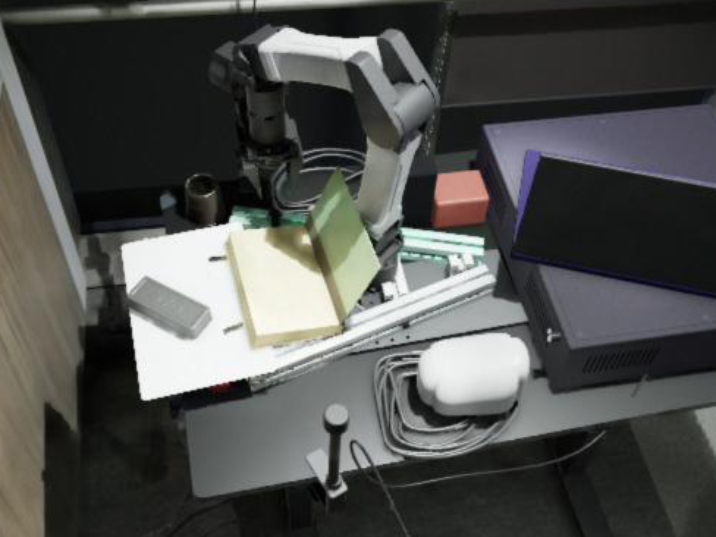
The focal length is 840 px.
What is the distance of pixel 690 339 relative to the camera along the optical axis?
124.9 centimetres

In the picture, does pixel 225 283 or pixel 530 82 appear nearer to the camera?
pixel 225 283

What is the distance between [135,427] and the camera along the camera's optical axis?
2.276 meters

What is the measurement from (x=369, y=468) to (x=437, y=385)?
15.8 centimetres

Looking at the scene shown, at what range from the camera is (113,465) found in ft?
7.233

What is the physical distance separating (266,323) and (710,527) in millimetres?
1534

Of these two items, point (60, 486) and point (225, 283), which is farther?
point (60, 486)

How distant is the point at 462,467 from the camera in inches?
88.71

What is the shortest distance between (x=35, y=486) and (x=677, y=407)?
1.263 meters

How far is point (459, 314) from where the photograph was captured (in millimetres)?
1367

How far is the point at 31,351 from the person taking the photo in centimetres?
181.4

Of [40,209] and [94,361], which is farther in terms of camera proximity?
[94,361]

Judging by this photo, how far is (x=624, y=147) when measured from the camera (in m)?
1.468

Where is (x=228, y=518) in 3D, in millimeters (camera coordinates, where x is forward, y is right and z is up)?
(2132, -330, -635)

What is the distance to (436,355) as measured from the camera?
1.218m

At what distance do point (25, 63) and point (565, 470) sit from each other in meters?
1.731

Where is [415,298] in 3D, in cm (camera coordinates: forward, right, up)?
(133.5, 9.2, -4.8)
